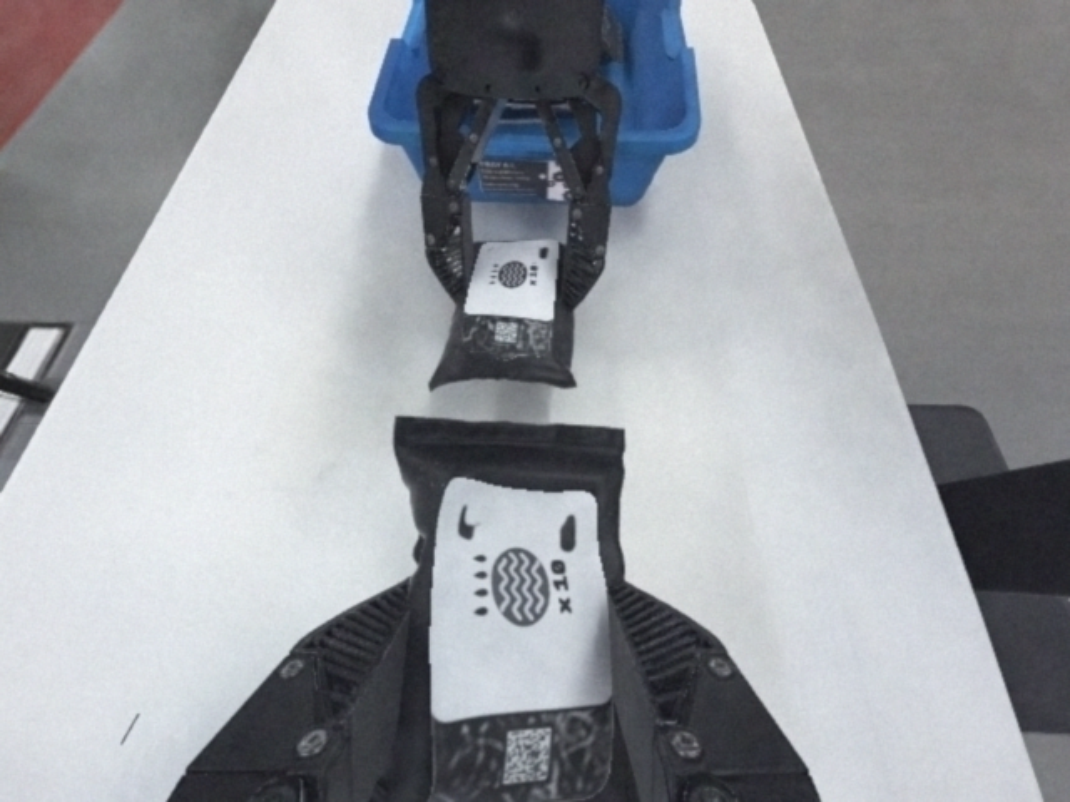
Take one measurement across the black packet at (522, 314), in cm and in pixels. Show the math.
Physical size ~ 8.0 cm
Endpoints: (451, 316), (575, 313)
Apparent size = sqrt((575 - 451)**2 + (316 - 313)**2) = 124 px
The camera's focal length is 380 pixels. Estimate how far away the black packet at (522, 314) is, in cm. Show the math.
Distance = focal length * physical size / apparent size = 380 * 8.0 / 124 = 24.5 cm
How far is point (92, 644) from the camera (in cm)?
21.8
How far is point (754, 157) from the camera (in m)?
0.37
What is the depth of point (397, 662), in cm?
10.2
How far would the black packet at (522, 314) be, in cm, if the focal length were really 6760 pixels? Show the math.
Distance = focal length * physical size / apparent size = 6760 * 8.0 / 124 = 436.1 cm
